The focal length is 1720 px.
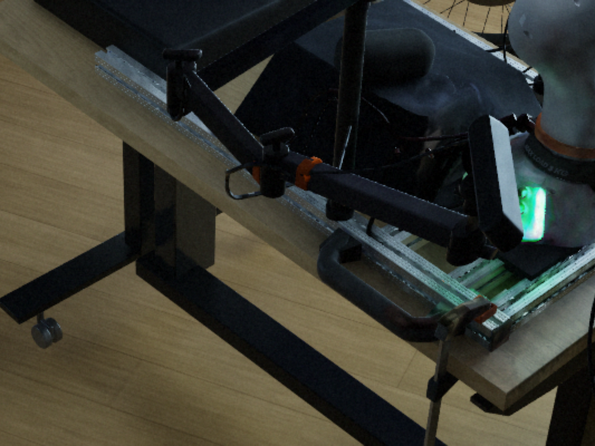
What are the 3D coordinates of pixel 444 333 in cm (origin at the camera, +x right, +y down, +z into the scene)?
(19.1, 14.4, 224.0)

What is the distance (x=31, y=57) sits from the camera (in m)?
2.77

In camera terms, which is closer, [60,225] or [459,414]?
[459,414]

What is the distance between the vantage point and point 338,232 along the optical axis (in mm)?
2425

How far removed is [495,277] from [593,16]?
1.366 feet

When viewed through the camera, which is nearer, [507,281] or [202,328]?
[507,281]

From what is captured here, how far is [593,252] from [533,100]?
31.9cm

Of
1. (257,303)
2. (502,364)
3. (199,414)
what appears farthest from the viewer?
(257,303)

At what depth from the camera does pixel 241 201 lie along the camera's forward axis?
8.253ft

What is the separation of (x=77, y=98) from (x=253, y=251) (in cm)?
95.0

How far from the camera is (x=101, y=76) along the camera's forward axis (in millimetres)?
2732

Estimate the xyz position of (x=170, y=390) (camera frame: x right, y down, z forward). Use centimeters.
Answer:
(-24.1, 31.9, 326.6)

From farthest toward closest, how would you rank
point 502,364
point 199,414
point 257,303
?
point 257,303 > point 199,414 > point 502,364

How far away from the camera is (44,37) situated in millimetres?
2811

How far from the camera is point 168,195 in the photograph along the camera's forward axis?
3.16 meters

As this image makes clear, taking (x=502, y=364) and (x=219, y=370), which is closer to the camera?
(x=502, y=364)

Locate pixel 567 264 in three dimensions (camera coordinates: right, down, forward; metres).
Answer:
(0.376, 0.058, 2.404)

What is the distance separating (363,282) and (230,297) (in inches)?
36.46

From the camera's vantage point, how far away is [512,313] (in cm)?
230.5

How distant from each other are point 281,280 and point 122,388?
440mm

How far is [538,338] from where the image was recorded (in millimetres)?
2324

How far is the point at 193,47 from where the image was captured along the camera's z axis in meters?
2.67

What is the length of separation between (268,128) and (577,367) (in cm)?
58.4
